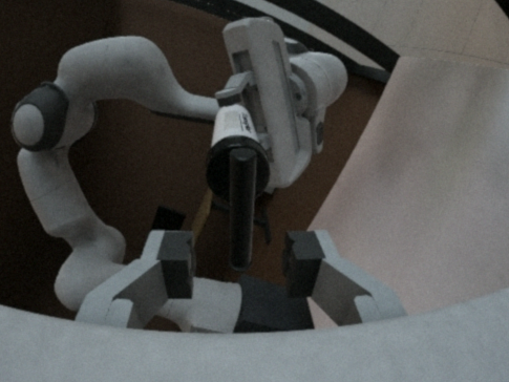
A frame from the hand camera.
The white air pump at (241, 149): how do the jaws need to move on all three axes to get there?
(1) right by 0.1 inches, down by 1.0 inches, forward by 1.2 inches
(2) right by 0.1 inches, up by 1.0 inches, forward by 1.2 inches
2

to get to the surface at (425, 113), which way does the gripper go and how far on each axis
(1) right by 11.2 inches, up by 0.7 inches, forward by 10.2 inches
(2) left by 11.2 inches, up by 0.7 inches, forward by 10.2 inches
1

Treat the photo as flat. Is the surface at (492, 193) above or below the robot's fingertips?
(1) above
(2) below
1

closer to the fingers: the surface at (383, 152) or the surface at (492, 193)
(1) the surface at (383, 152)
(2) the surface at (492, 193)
2

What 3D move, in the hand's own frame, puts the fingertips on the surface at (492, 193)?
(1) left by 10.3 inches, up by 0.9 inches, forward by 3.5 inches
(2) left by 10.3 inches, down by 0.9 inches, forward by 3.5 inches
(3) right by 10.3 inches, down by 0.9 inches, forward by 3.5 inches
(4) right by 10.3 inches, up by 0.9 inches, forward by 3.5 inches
3

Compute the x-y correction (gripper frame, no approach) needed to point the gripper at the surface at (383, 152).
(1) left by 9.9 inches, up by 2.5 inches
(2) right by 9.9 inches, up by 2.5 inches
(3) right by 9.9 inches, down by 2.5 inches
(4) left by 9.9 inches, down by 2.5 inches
3

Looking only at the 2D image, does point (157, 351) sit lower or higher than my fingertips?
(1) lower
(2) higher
1

